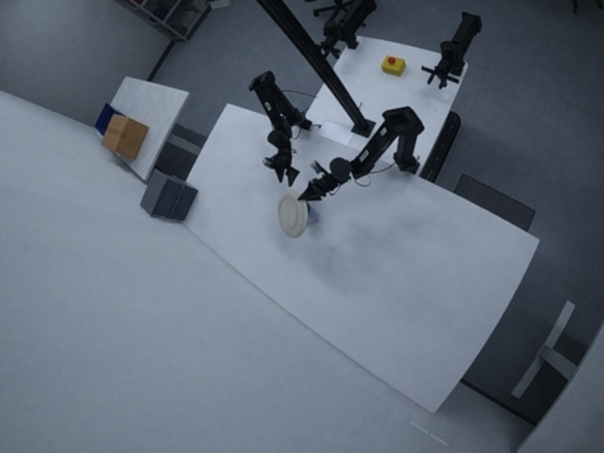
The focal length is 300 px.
As the crow flies, the surface at <401, 160> to the storage box at <184, 200> is 1.25m.
The range from the camera to the carton at <132, 138> is 2.16m.
Seen from the camera, the surface at <491, 134> lies at a depth of 1.71m.
